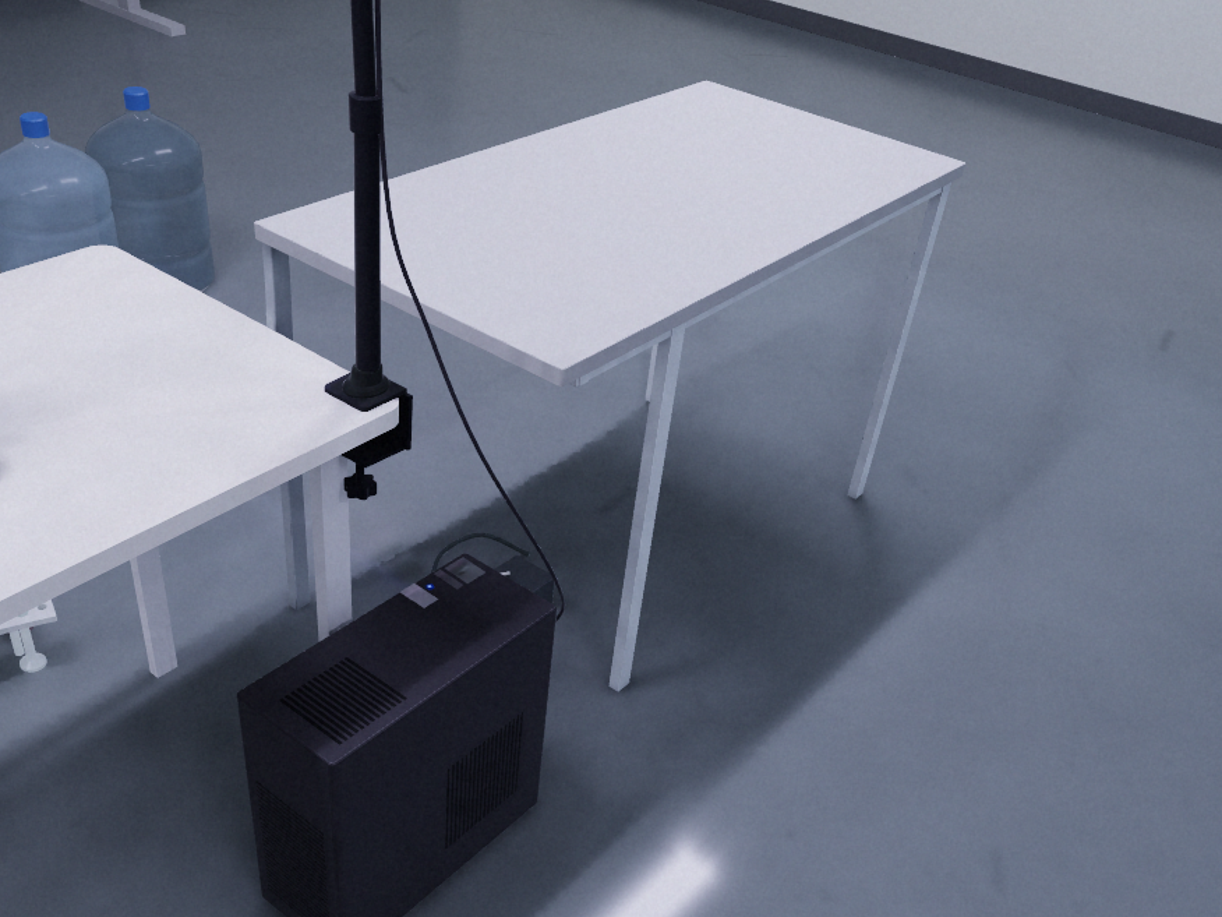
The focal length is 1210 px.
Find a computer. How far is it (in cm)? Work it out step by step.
Pixel: (454, 725)
Edge pixels: (256, 858), (554, 605)
Size in pixels = sqrt((554 - 256)^2 + (858 - 605)^2) = 391 px
Physical size: about 54.0 cm
Distance = focal length * physical size / size in pixels = 1210 * 54.0 / 391 = 167.1 cm
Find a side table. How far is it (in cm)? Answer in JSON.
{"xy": [656, 232], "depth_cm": 189.9}
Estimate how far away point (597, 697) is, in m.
2.170
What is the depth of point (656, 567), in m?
2.480
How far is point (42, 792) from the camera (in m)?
1.896
